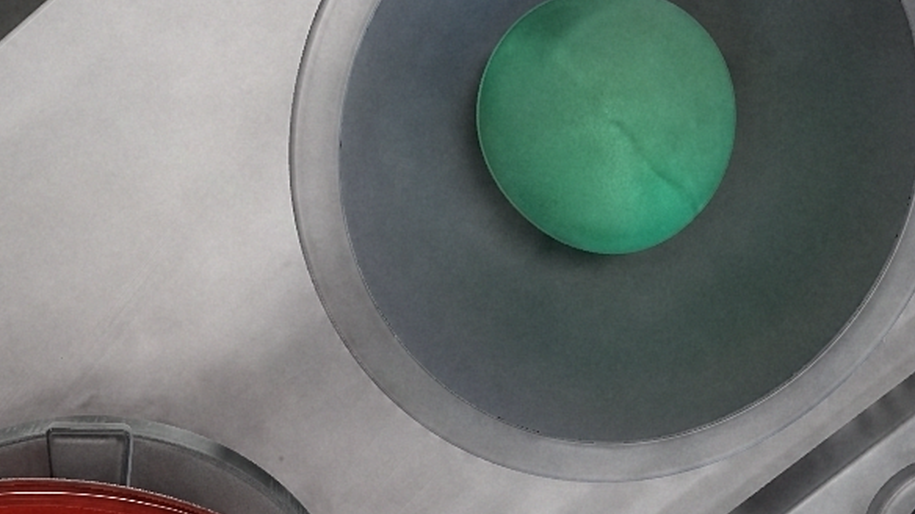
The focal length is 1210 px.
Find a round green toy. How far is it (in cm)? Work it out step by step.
Position in the image: (558, 129)
Endpoints: (476, 120), (735, 120)
Span in pixels = 735 - 476 = 259 px
Physical span ≈ 6.4 cm
Distance from the camera = focal length × physical span / span in pixels = 1210 × 6.4 / 259 = 29.9 cm
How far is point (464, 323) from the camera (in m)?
0.33
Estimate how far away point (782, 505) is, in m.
0.31
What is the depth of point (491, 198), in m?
0.35
